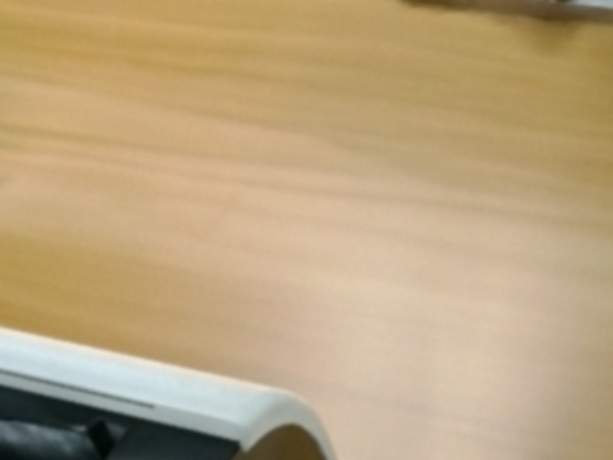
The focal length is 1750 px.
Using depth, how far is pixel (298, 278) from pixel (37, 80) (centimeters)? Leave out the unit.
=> 15.8
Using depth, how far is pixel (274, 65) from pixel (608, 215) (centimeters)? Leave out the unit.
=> 14.9
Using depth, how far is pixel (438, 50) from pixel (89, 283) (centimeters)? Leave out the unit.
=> 16.0
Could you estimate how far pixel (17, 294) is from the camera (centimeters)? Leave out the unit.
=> 64.9
